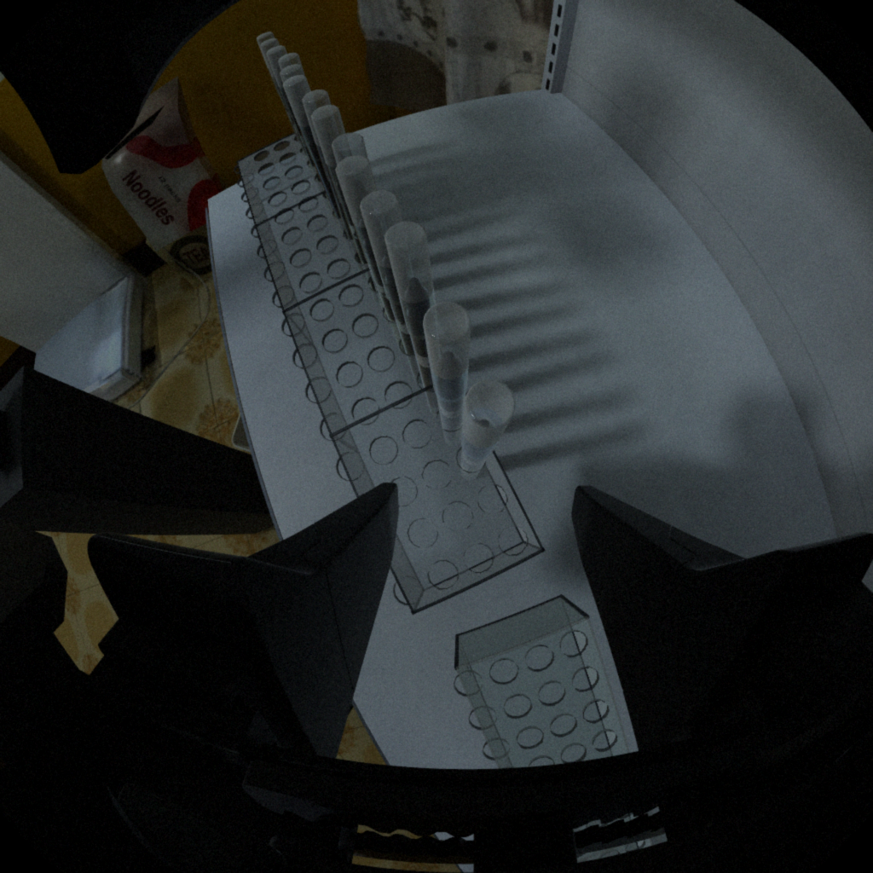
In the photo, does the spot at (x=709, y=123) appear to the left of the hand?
no

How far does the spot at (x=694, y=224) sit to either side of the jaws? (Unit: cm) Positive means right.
17.2

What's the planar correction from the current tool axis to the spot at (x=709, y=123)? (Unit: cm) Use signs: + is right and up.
15.8, 19.3

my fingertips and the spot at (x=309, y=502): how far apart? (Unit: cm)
12.8

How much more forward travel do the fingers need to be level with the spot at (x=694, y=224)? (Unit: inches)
7.0

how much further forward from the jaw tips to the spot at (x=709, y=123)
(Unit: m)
0.127

